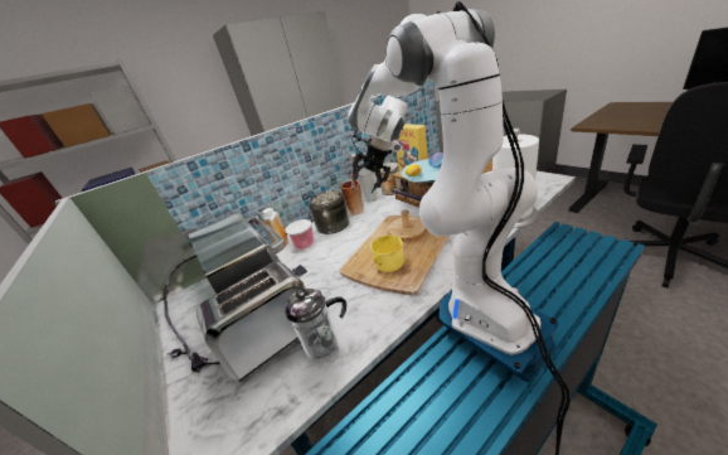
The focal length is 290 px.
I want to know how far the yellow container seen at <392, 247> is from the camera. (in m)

Approximately 1.033 meters.

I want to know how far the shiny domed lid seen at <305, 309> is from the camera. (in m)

Approximately 0.672 meters.

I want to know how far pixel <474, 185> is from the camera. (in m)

Approximately 0.557 meters.

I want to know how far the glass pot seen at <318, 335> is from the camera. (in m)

Approximately 0.709 meters.

